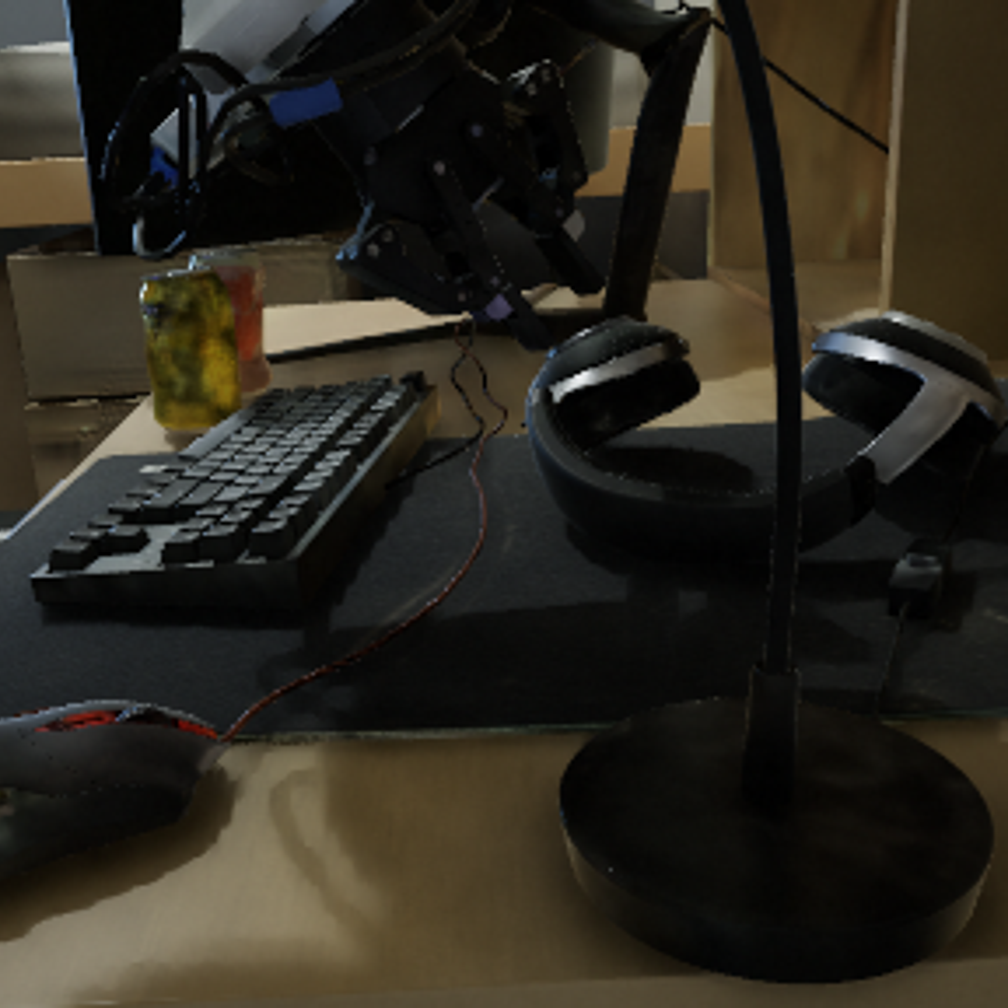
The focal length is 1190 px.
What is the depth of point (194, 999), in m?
0.311
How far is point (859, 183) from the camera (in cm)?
141.4
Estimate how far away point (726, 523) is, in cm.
53.5
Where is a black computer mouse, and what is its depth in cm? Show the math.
Location: (127, 789)
Edges: (9, 721), (53, 860)
Span in the image = √((53 - 9)² + (860 - 721)²) = 146 px
True span ≈ 4.8 cm
Depth = focal length · true span / span in the image = 1190 · 4.8 / 146 = 39.1 cm
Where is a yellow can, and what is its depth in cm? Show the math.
Location: (204, 383)
Edges: (147, 356), (237, 345)
Span in the image = √((237 - 147)² + (356 - 345)²) = 91 px
True span ≈ 6.7 cm
Depth = focal length · true span / span in the image = 1190 · 6.7 / 91 = 87.6 cm
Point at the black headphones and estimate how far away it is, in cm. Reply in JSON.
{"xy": [600, 393], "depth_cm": 67.1}
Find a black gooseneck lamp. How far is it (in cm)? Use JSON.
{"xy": [852, 866], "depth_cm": 31.3}
